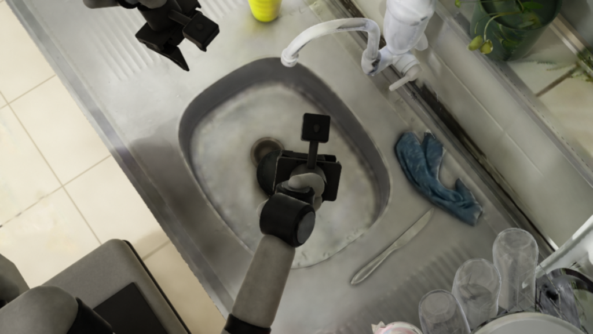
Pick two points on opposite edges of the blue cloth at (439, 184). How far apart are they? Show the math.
Real size ≈ 18.6 cm
Endpoints: (407, 131), (460, 219)
Apparent size = √((460 - 407)² + (219 - 131)²) = 103 px
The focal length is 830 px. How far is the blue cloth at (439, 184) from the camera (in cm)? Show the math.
Distance = focal length · real size / apparent size = 830 · 18.6 / 103 = 149.9 cm
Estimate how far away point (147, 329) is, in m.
2.01
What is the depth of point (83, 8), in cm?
161.0
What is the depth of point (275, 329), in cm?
140.7
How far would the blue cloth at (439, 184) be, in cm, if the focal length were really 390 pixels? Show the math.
Distance = focal length · real size / apparent size = 390 · 18.6 / 103 = 70.4 cm
